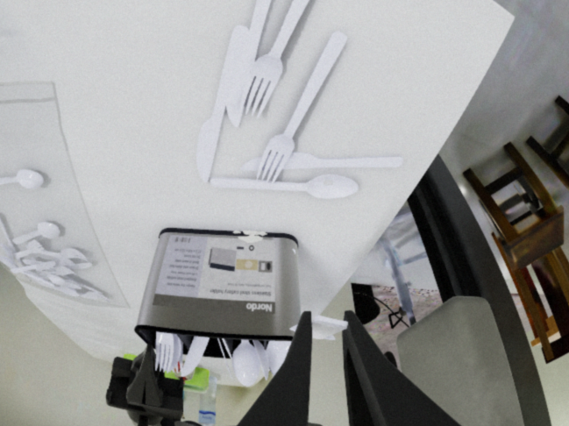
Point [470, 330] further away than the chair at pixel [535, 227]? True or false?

False

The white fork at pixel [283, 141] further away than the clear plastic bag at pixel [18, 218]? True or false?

False

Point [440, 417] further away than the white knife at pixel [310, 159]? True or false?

False

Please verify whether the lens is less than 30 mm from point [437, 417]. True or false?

False

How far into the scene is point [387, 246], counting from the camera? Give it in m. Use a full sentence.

Seen from the camera, point [387, 246] lies at a depth of 1.356 m.

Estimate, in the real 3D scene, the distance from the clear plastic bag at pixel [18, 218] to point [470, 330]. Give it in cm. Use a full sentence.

The actual distance between the clear plastic bag at pixel [18, 218] and point [470, 330] is close to 66.6 cm.

